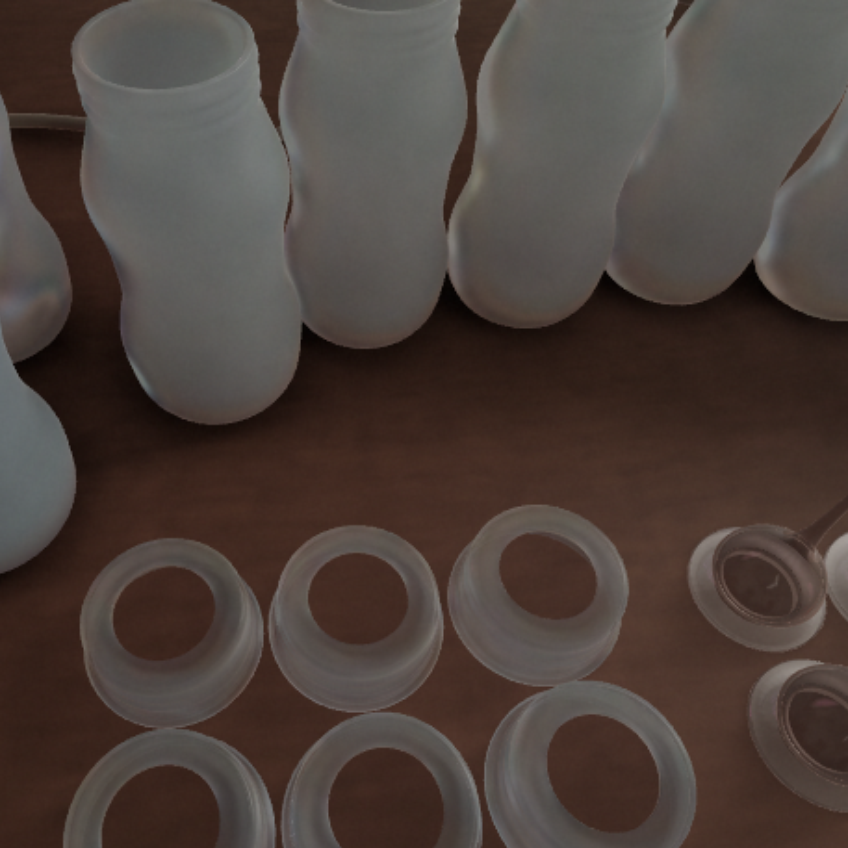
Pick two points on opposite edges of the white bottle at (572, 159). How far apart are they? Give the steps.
True span ≈ 4.2 cm
Opposite edges: (477, 140), (628, 170)
Span in the image = √((628 - 477)² + (170 - 140)²) = 154 px
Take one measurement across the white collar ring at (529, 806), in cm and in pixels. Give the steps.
True span ≈ 4.4 cm
Opposite edges: (484, 785), (695, 785)
Span in the image = 695 - 484 = 211 px
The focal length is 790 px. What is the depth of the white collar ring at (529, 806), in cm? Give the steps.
Depth = focal length · true span / span in the image = 790 · 4.4 / 211 = 16.5 cm
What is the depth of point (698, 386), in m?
0.248
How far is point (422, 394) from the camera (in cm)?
24.5
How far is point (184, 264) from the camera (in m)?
0.181
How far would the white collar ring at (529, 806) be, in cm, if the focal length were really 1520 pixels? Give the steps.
Depth = focal length · true span / span in the image = 1520 · 4.4 / 211 = 31.7 cm
